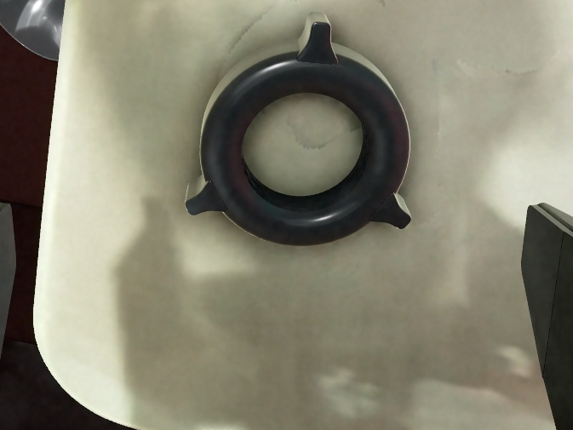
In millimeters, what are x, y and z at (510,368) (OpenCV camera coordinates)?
(72, 49, 234)

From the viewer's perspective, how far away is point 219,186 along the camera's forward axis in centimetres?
18.5

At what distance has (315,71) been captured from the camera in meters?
0.17

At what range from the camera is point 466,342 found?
229mm

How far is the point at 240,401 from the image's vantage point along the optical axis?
23.5cm

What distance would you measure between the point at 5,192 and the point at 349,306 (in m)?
0.85

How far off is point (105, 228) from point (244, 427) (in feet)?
0.28

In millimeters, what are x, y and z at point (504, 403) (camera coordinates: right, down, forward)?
(72, 62, 241)

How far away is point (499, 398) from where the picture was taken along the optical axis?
24.0 cm

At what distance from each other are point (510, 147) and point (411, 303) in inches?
2.17

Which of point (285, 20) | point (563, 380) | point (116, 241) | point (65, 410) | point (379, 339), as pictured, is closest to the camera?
point (563, 380)

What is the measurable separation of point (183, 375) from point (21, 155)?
789 millimetres

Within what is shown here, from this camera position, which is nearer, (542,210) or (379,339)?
(542,210)

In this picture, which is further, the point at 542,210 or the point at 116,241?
the point at 116,241

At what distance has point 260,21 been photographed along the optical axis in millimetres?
180

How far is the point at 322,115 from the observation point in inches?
7.57

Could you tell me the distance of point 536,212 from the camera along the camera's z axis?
0.12m
